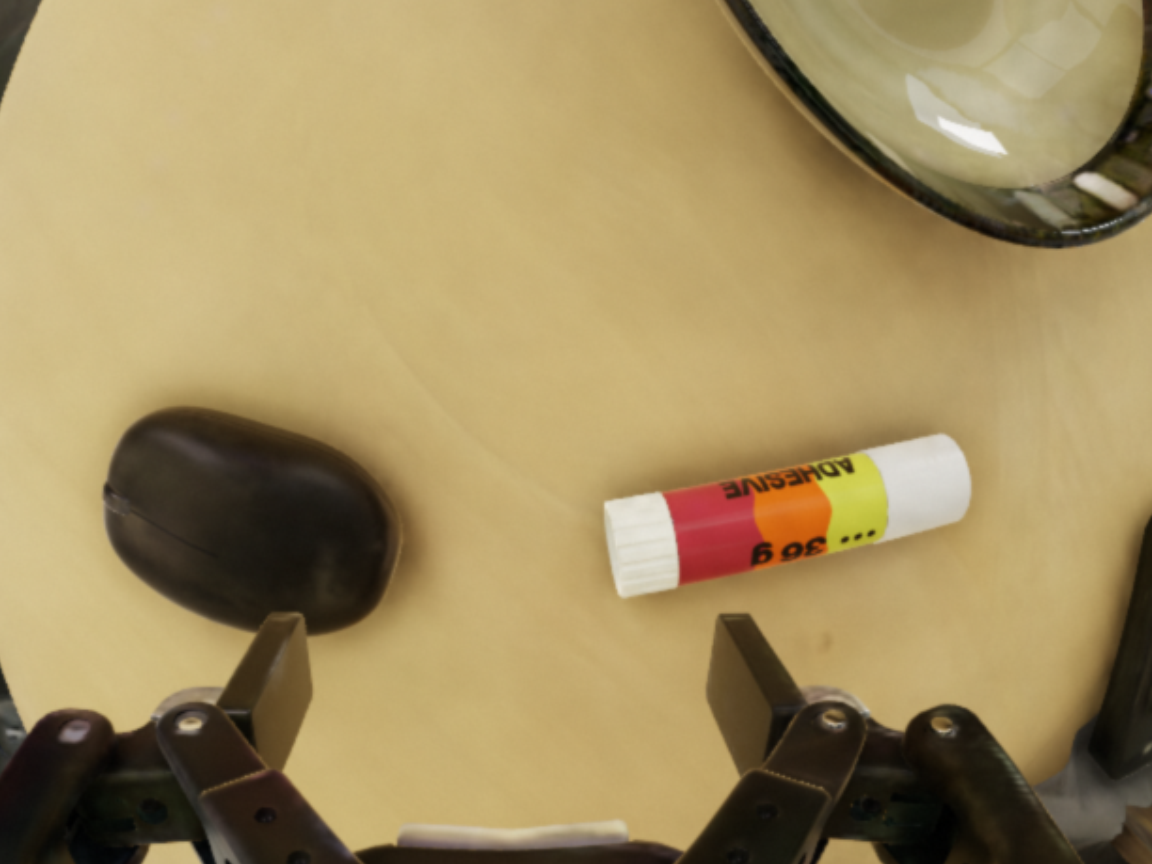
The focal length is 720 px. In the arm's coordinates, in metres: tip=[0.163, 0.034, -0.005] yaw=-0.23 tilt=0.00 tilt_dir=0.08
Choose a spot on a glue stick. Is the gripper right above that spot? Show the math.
Glue stick: at (669, 529)
Going straight down, the gripper lands at: (504, 526)
Gap right in the picture ~ 0.045 m
Gap up in the picture ~ 0.009 m
Picture right, in the arm's axes = (cos(yaw), sin(yaw)) = (cos(-0.23), sin(-0.23)) = (0.974, -0.228)
Picture up, in the arm's axes = (-sin(yaw), cos(yaw)) = (0.228, 0.974)
Move = gap right * picture right + gap up * picture up = 0.045 * (0.974, -0.228) + 0.009 * (0.228, 0.974) = (0.046, -0.001) m
Target = tip + move = (0.163, 0.034) + (0.046, -0.001) = (0.209, 0.033) m
Distance to move = sqrt(0.046**2 + (-0.001)**2) = 0.046 m
Lined up (within 0.02 m)? 0.046 >= 0.02, so no
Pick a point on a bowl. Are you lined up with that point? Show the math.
Bowl: at (1077, 48)
Going straight down, the gripper lands at: (504, 526)
Gap right in the picture ~ 0.193 m
Gap up in the picture ~ 0.164 m
Picture right, in the arm's axes = (cos(yaw), sin(yaw)) = (cos(-0.23), sin(-0.23)) = (0.974, -0.228)
Picture up, in the arm's axes = (-sin(yaw), cos(yaw)) = (0.228, 0.974)
Move = gap right * picture right + gap up * picture up = 0.193 * (0.974, -0.228) + 0.164 * (0.228, 0.974) = (0.225, 0.116) m
Target = tip + move = (0.163, 0.034) + (0.225, 0.116) = (0.388, 0.150) m
Distance to move = sqrt(0.225**2 + 0.116**2) = 0.253 m
Lined up (within 0.02 m)? 0.253 >= 0.02, so no
